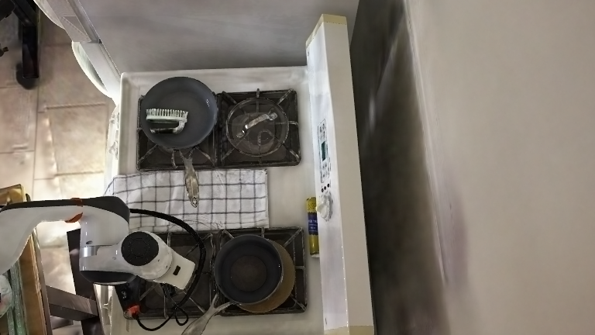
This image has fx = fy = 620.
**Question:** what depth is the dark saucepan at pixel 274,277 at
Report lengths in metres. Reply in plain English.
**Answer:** Roughly 1.53 m.

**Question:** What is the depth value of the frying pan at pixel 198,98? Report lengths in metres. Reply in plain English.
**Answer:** Roughly 1.69 m.

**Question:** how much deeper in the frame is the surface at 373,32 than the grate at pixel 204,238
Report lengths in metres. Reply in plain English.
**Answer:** By about 0.49 m.

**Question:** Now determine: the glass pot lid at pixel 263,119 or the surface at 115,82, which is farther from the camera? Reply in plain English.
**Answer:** Probably the surface at 115,82.

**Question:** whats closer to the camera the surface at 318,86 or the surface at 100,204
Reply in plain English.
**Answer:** That's the surface at 100,204.

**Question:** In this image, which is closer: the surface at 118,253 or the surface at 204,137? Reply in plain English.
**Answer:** Pretty sure it's the surface at 118,253.

